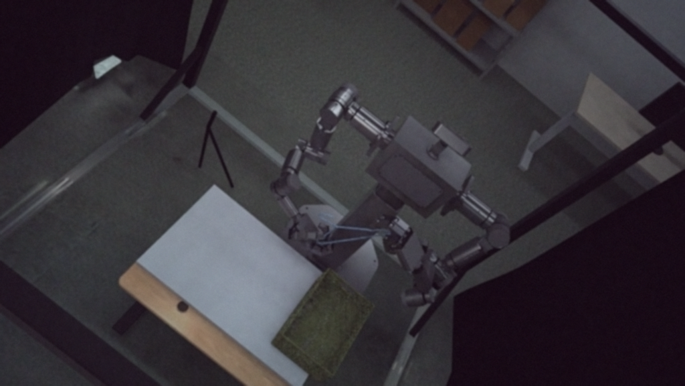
Question: The green woven basket at column 340, row 350 from the spot at pixel column 5, row 359, distance?
Answer: 1.40 m

Question: How far away does the spot at pixel column 401, row 277 sit from the point where this was shot?
Answer: 3.51 m

Question: Please tell me the depth of the green woven basket at column 340, row 350 as seen from the camera.
Answer: 2.32 m

Question: Estimate the distance that separates the spot at pixel column 383, row 155 and the spot at pixel column 154, row 214.
Answer: 1.44 m

Question: how far past the spot at pixel column 383, row 155 is the spot at pixel column 154, row 214, depth-wise
Answer: 0.82 m

Question: I need to know if the spot at pixel column 329, row 357 is closer than 5.1 m to the camera. Return a boolean.
Answer: True

